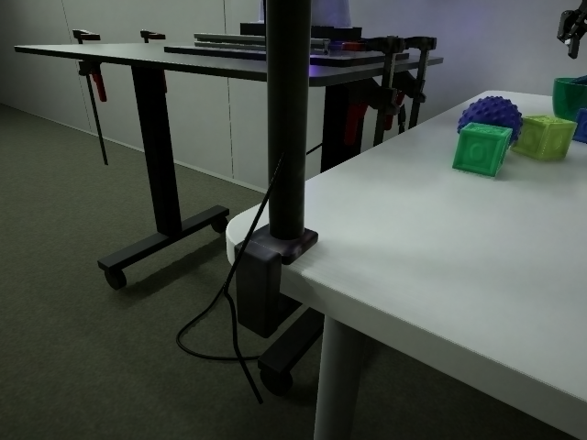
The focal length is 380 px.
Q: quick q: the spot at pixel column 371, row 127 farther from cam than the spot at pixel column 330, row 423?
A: yes
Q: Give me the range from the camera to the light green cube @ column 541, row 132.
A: 21.5 inches from the camera.
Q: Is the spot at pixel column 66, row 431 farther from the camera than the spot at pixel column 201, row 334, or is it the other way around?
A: I'd go with the spot at pixel column 201, row 334.
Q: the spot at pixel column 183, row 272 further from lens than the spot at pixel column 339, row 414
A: yes
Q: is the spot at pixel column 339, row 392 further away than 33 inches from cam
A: no
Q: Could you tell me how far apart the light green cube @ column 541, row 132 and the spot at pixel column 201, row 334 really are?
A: Just about 37.1 inches.
